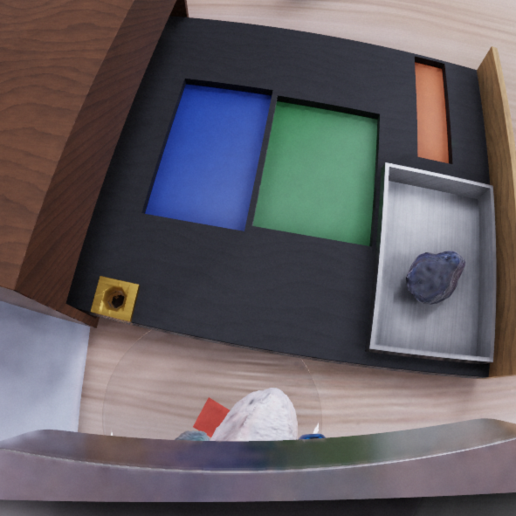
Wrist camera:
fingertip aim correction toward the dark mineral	7 centimetres right and 3 centimetres up.
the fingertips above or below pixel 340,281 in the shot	Below.
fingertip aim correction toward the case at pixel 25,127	8 centimetres left and 10 centimetres up.
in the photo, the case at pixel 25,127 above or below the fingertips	Above.
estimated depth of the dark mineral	17 centimetres.
